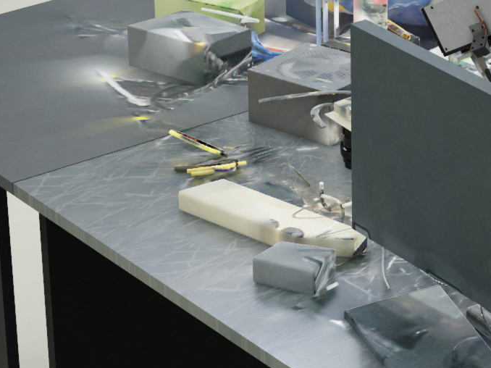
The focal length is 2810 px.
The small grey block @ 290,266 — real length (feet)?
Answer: 0.4 feet
